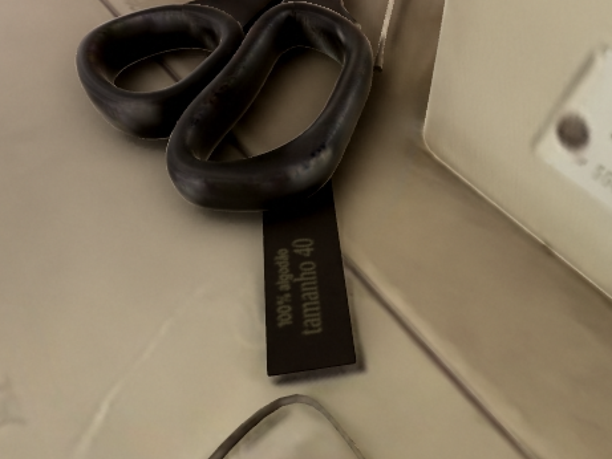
Question: Does the black tag at (x=315, y=267) or the black handled scissors at (x=236, y=13) sit farther from the camera?
Answer: Of the black tag at (x=315, y=267) and the black handled scissors at (x=236, y=13), the one farther from the camera is the black handled scissors.

Question: Give me the range from the camera to the surface at (x=202, y=289).
Answer: In camera coordinates, the surface at (x=202, y=289) has a depth of 8.0 cm.

Question: The black tag at (x=315, y=267) to the surface at (x=365, y=401), how far?
Answer: The straight-line distance between the black tag at (x=315, y=267) and the surface at (x=365, y=401) is 2.8 cm.

